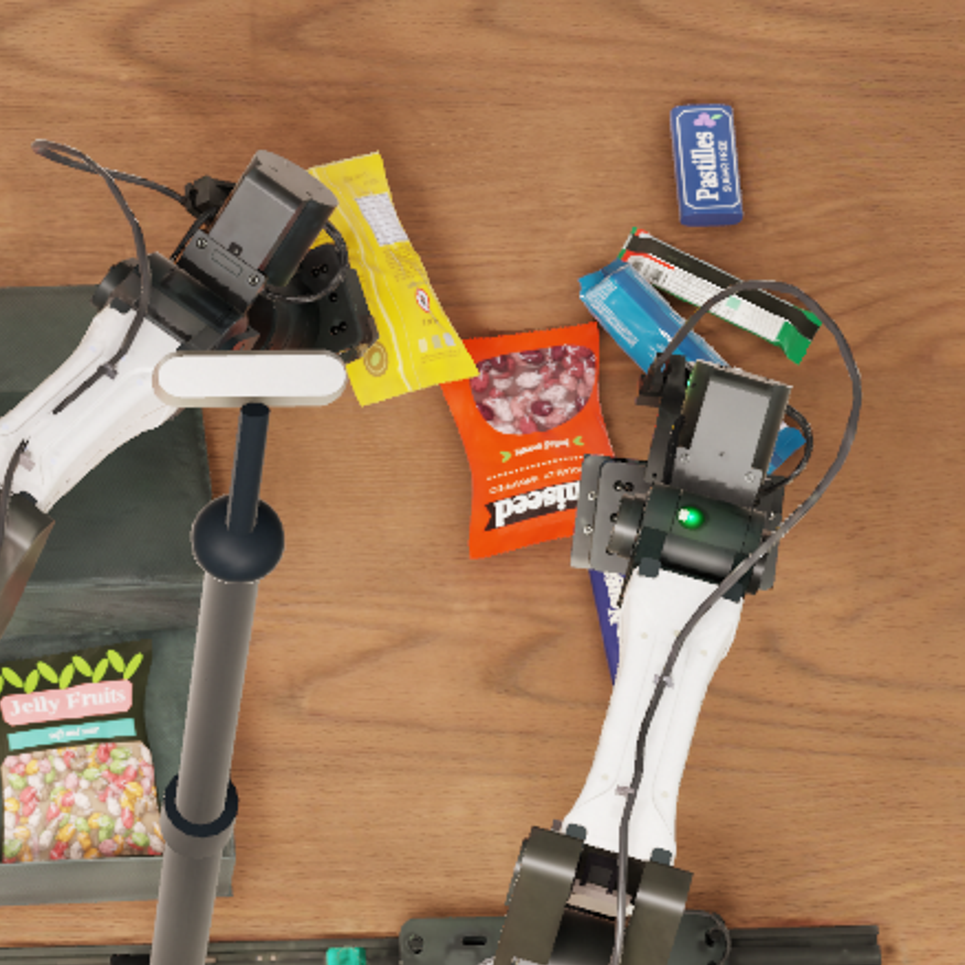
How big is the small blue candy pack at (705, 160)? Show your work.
True span ≈ 8.3 cm
Edges: (699, 103), (712, 226)
Span in the image = √((712 − 699)² + (226 − 103)²) = 124 px
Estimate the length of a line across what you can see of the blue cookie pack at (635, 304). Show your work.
True span ≈ 4.0 cm
Edges: (608, 331), (653, 288)
Span in the image = √((653 − 608)² + (331 − 288)²) = 62 px
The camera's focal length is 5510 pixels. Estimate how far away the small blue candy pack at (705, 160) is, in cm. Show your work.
Distance from the camera = focal length × true span ÷ span in the image = 5510 × 8.3 ÷ 124 = 368.8 cm
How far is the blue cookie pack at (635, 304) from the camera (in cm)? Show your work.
Distance from the camera = focal length × true span ÷ span in the image = 5510 × 4.0 ÷ 62 = 355.5 cm
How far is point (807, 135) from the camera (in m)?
3.641
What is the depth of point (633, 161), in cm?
362.5
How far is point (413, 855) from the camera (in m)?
3.437
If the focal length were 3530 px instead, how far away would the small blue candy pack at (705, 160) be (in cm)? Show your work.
Distance from the camera = focal length × true span ÷ span in the image = 3530 × 8.3 ÷ 124 = 236.3 cm
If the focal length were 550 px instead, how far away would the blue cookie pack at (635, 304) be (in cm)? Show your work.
Distance from the camera = focal length × true span ÷ span in the image = 550 × 4.0 ÷ 62 = 35.5 cm
